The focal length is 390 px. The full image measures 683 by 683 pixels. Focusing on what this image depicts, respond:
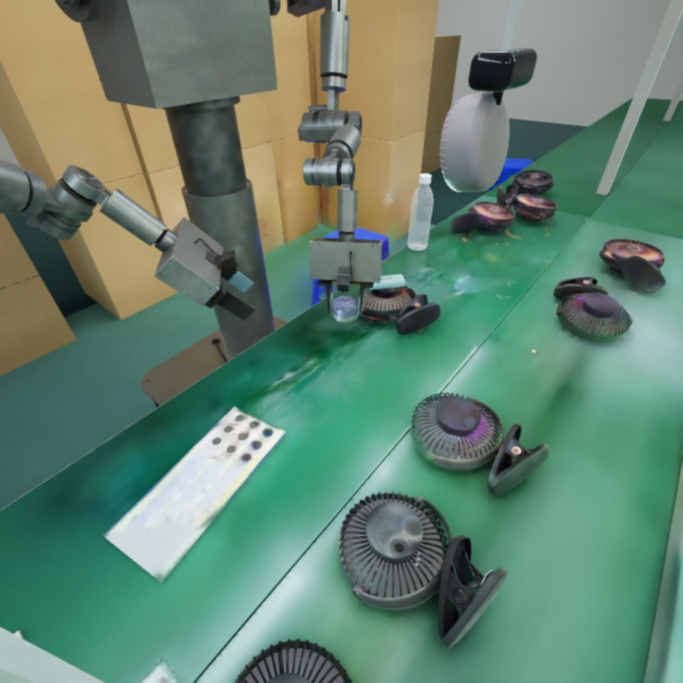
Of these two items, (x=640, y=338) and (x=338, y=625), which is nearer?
(x=338, y=625)

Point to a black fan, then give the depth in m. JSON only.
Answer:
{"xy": [382, 537], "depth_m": 0.499}

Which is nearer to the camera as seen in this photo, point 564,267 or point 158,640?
point 158,640

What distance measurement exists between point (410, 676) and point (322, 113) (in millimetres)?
1058

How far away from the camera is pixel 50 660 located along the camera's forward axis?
0.303 meters

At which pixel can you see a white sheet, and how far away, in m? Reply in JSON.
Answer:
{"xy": [170, 516], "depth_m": 0.588}

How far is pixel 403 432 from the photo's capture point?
27.67 inches

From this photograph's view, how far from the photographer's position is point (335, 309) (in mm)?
858

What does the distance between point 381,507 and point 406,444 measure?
0.177 m

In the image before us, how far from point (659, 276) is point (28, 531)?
144.1cm

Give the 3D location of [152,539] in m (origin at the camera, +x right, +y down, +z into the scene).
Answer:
(-0.274, 0.287, 0.562)

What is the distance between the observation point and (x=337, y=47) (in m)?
0.868

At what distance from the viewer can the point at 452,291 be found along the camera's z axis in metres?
1.068

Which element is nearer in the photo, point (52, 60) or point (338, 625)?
point (338, 625)

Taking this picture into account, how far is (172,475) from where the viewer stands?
2.106 feet

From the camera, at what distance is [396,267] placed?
1179mm

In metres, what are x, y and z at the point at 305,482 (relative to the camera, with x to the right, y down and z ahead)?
(-0.059, 0.229, 0.630)

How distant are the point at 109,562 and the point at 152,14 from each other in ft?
2.662

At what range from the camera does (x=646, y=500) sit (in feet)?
1.977
